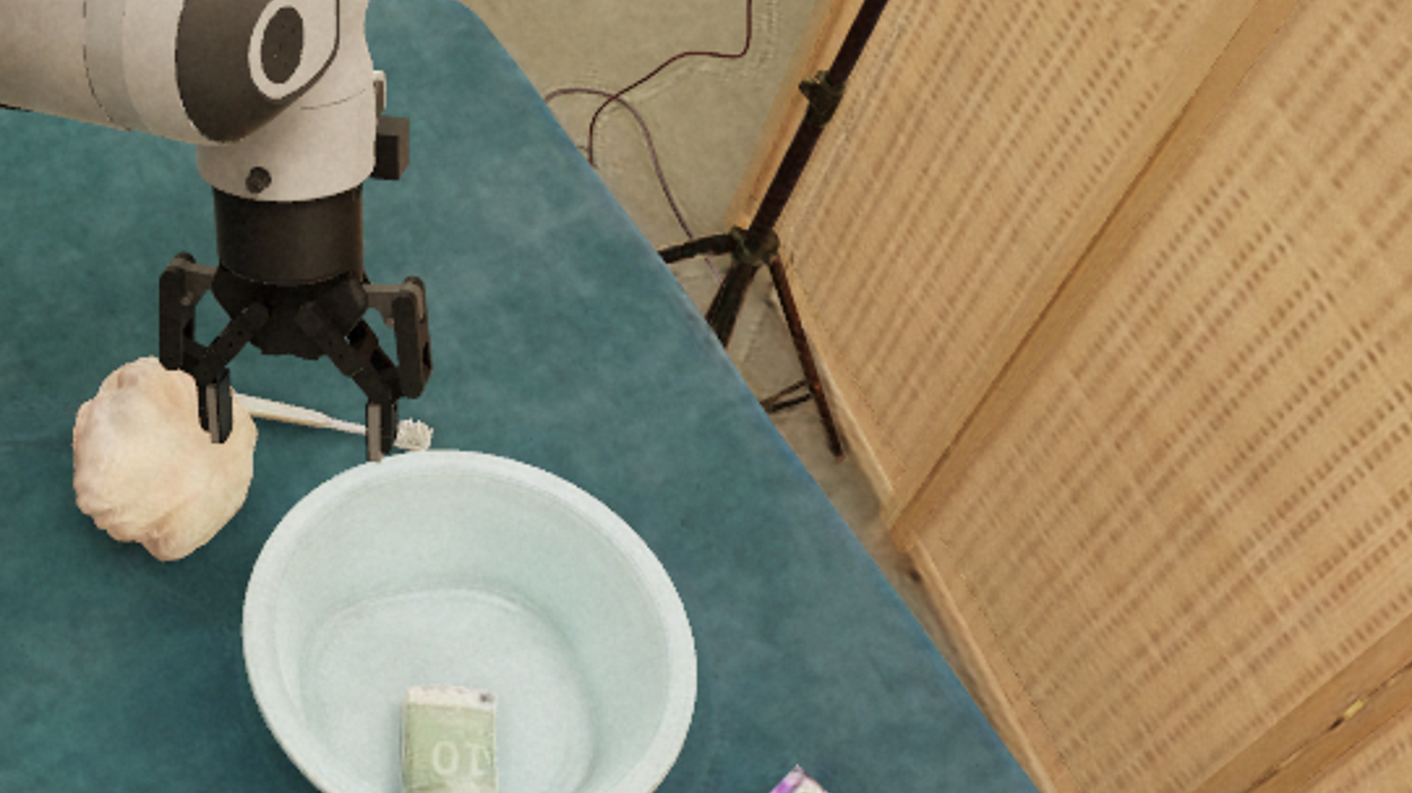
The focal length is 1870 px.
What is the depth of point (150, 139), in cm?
131.4
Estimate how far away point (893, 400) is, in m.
2.188
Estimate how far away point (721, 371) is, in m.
1.314
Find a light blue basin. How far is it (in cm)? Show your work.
Pixel: (392, 583)
Edge pixels: (250, 580), (688, 726)
Span in the image = √((688 - 250)² + (726 - 580)²) = 462 px
Actual span ≈ 26.0 cm
Distance = focal length × actual span / span in the image = 1870 × 26.0 / 462 = 105.2 cm
